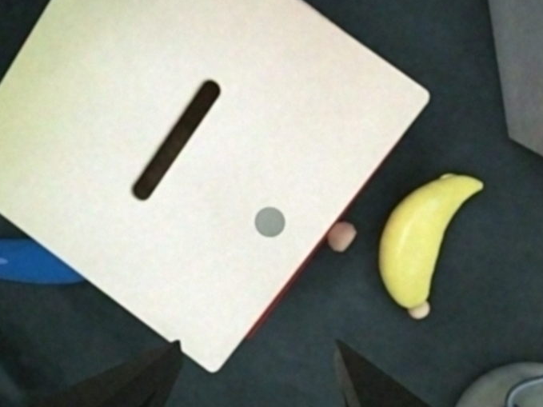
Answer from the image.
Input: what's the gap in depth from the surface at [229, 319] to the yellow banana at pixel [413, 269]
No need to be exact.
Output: 4 cm
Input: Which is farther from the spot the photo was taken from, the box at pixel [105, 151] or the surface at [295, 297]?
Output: the surface at [295, 297]
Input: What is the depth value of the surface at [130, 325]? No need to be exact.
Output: 28 cm
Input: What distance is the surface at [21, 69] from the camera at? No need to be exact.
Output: 17 cm
